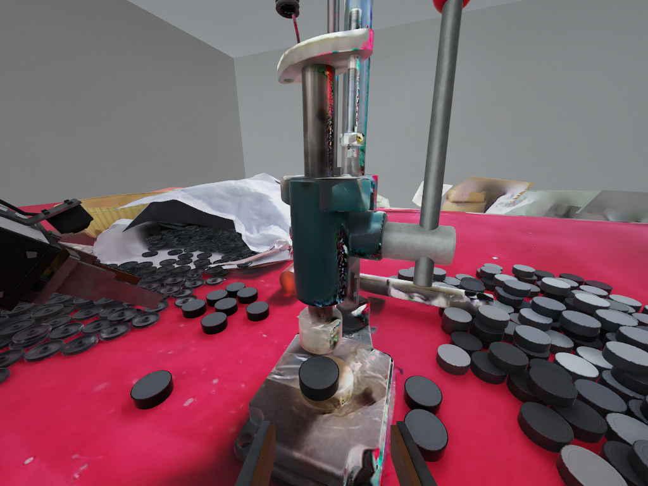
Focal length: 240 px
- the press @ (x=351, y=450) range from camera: 17.3 cm
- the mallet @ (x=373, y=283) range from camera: 39.6 cm
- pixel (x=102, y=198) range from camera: 89.5 cm
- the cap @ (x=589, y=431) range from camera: 19.9 cm
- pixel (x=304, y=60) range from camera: 13.7 cm
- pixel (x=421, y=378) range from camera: 24.9 cm
